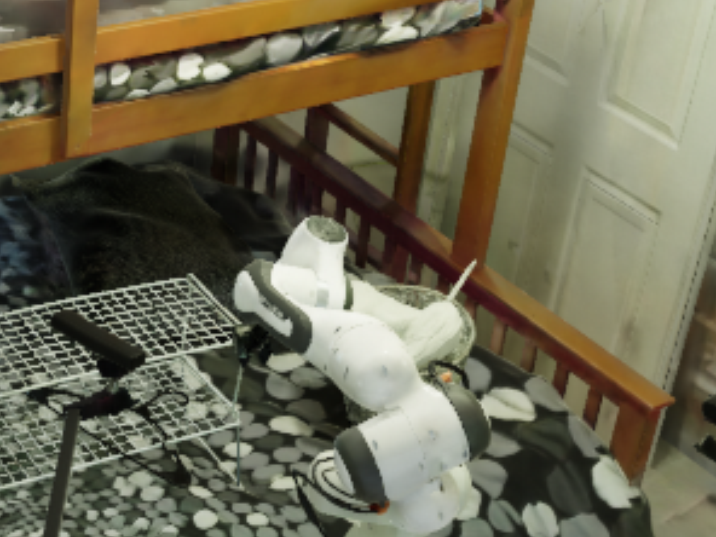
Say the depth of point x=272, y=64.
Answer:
2.99 m
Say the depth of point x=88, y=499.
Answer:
2.96 m
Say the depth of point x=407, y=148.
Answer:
3.78 m
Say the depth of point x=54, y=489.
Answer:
2.29 m
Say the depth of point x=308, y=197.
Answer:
4.19 m
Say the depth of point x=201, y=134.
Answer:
4.42 m
